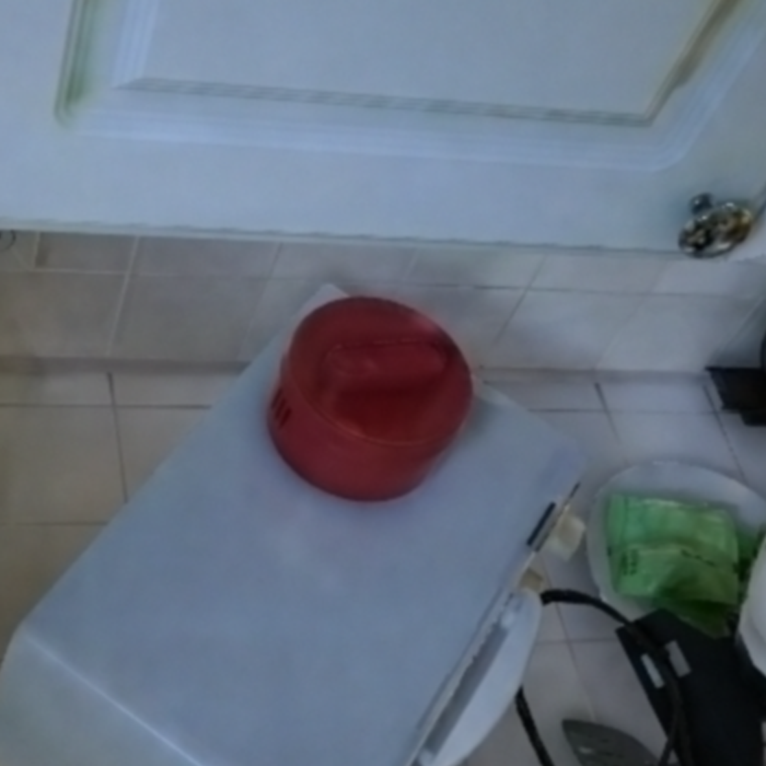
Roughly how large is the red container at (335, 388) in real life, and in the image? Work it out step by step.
True size ≈ 13.2 cm
Edges: (337, 496), (401, 304)
Apparent size = √((401 - 337)² + (496 - 304)²) = 202 px
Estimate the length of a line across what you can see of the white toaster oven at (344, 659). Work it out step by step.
True size ≈ 24.1 cm
Edges: (140, 487), (462, 759)
Apparent size = √((462 - 140)² + (759 - 487)²) = 422 px
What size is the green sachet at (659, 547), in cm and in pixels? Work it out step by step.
True size ≈ 10.0 cm
Edges: (606, 543), (737, 554)
Apparent size = √((737 - 606)² + (554 - 543)²) = 131 px
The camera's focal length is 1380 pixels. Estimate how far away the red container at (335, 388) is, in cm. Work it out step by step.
Distance = focal length · true size / apparent size = 1380 · 13.2 / 202 = 90.2 cm
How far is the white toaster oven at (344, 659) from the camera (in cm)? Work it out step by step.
Distance = focal length · true size / apparent size = 1380 · 24.1 / 422 = 78.8 cm
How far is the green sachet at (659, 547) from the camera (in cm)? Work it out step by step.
Distance = focal length · true size / apparent size = 1380 · 10.0 / 131 = 105.3 cm
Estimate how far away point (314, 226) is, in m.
0.57
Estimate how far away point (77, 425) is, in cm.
109.7
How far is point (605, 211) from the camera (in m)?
0.59
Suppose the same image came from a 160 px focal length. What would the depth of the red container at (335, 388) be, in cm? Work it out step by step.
Distance = focal length · true size / apparent size = 160 · 13.2 / 202 = 10.5 cm
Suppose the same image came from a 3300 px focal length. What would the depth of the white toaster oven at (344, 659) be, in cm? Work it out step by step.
Distance = focal length · true size / apparent size = 3300 · 24.1 / 422 = 188.5 cm
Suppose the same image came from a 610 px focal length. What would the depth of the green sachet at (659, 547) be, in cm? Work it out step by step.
Distance = focal length · true size / apparent size = 610 · 10.0 / 131 = 46.6 cm
